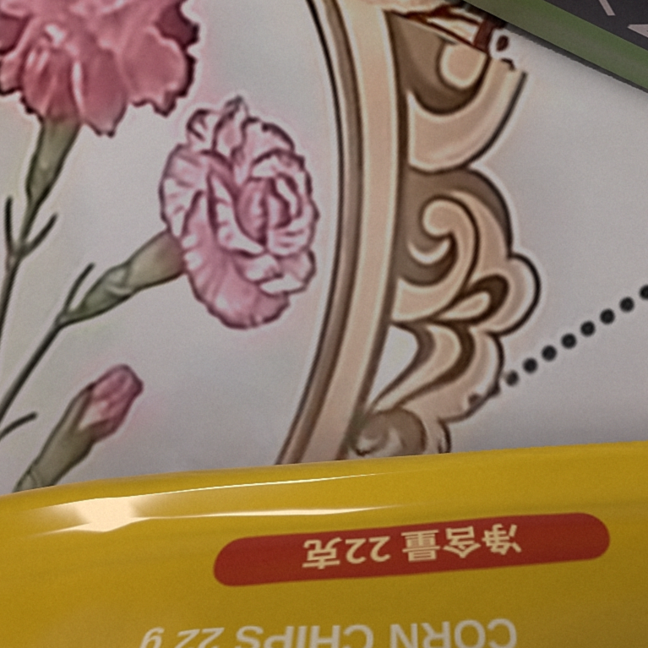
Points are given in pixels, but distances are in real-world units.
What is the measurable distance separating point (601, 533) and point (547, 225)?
0.424 ft

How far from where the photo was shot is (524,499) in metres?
0.085

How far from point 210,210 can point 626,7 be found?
9.6 cm

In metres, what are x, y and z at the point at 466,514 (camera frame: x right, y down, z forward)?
(0.013, 0.017, 0.085)

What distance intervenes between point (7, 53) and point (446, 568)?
173mm

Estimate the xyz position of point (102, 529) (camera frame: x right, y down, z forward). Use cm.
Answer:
(-2.0, 1.9, 8.6)

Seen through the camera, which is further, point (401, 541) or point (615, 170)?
point (615, 170)

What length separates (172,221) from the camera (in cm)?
21.1

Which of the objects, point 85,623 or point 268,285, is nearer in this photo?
point 85,623

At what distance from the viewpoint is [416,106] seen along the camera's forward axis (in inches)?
8.04

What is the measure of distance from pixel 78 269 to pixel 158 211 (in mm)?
22

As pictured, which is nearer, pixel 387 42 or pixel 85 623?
pixel 85 623

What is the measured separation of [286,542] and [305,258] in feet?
0.421

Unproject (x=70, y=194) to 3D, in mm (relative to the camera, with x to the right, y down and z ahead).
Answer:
(-56, -29, 211)

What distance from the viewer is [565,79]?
20.1 centimetres

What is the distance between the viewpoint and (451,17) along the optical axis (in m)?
0.203

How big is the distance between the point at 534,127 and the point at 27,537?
0.493ft

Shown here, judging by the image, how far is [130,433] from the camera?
21.1 centimetres

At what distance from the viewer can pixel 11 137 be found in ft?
0.690

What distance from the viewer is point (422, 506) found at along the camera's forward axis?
85mm

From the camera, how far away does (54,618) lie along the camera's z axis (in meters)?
0.081
